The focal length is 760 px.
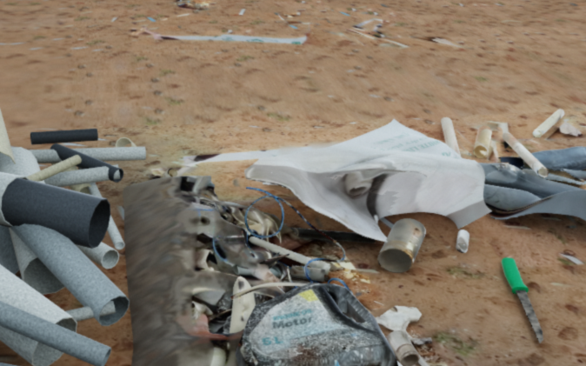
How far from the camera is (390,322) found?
4.405 ft

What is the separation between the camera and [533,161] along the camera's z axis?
6.178ft

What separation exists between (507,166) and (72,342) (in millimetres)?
1186

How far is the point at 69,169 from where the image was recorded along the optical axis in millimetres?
1667

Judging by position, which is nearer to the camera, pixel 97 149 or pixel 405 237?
pixel 405 237

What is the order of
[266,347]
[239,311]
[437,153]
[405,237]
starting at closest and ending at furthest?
[266,347] → [239,311] → [405,237] → [437,153]

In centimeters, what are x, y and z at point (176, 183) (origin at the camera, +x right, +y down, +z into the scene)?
(-25.4, 0.2, 165.4)

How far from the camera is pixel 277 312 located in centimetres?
122.5

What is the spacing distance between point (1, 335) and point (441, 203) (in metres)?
0.976

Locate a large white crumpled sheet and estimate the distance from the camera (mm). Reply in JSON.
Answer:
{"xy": [436, 172], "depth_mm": 1501}

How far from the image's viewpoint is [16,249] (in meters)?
1.339

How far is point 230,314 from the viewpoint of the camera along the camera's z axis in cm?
130.6

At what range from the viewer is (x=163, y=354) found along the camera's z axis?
1.182m

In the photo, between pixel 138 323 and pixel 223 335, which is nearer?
pixel 223 335

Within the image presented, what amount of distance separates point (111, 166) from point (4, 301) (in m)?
0.560

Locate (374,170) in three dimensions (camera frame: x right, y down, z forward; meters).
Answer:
(0.170, -0.025, 1.584)

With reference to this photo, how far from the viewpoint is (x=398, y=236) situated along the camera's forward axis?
4.972 feet

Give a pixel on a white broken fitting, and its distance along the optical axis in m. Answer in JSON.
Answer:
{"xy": [395, 322], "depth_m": 1.343}

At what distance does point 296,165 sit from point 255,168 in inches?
3.68
